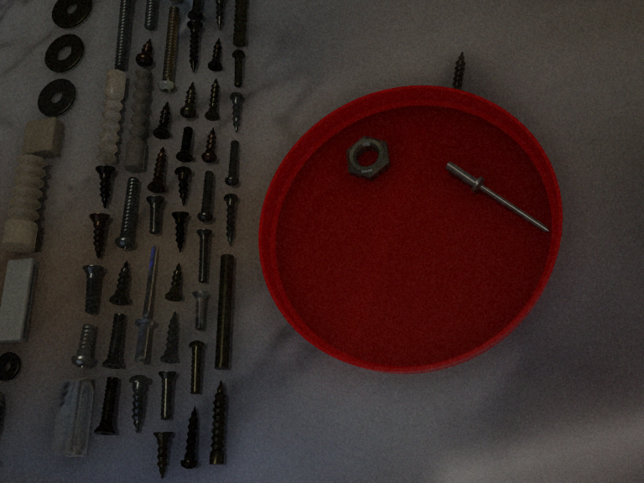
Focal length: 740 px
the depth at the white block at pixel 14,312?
29.5cm

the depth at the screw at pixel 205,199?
28.7cm

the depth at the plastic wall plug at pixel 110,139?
30.9cm

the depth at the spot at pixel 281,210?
27.9cm

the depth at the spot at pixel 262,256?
26.5cm

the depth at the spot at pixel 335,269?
26.5cm

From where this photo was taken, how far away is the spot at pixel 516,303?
24.2cm

